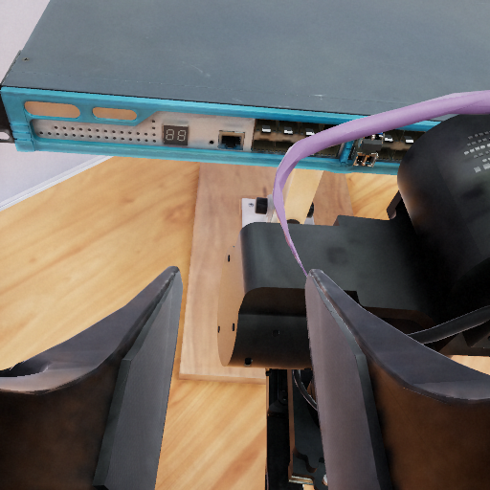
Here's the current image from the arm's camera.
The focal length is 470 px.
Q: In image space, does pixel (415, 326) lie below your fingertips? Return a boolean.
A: True
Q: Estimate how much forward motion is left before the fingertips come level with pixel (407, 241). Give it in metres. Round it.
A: 0.05
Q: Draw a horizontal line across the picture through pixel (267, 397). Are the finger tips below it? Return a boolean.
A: False
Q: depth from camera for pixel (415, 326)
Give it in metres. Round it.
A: 0.21
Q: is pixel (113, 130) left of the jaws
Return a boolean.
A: True
